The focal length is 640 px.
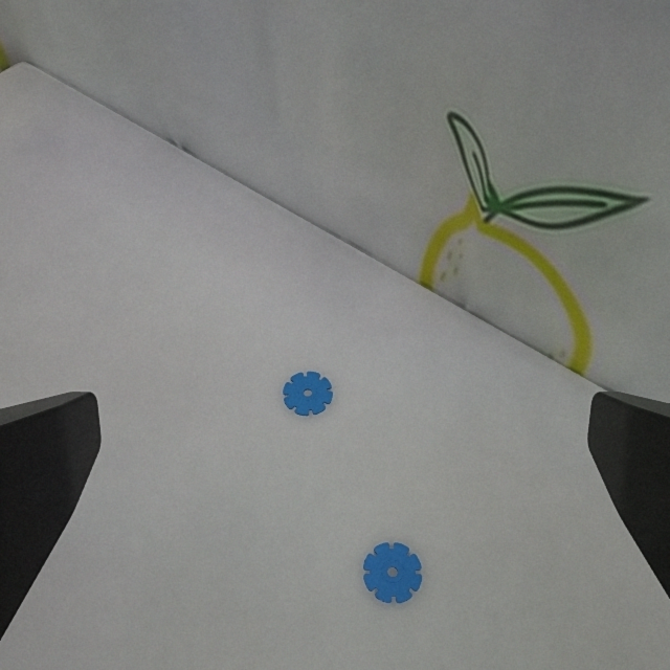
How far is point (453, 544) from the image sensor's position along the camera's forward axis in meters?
0.37

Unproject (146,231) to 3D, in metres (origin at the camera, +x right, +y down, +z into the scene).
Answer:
(-0.150, -0.082, 0.511)

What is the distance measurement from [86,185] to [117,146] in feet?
0.18

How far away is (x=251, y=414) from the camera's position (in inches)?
16.49

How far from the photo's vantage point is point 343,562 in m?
0.36

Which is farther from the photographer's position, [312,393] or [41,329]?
[41,329]

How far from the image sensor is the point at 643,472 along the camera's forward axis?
0.309 feet

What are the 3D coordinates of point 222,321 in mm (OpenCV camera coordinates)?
(-81, -9, 461)

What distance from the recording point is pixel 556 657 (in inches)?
13.26

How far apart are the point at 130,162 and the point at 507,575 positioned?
17.40 inches

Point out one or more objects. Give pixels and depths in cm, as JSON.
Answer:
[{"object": "blue notched disc", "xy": [317, 393], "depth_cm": 42.5}]

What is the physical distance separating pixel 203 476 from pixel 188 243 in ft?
0.64

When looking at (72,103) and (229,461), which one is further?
(72,103)

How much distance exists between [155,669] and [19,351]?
23.5 cm

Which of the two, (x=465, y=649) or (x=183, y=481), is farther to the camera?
(x=183, y=481)

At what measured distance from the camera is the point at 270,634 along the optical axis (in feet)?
1.13

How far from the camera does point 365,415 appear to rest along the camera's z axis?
418mm

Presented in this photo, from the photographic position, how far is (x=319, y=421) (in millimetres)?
416
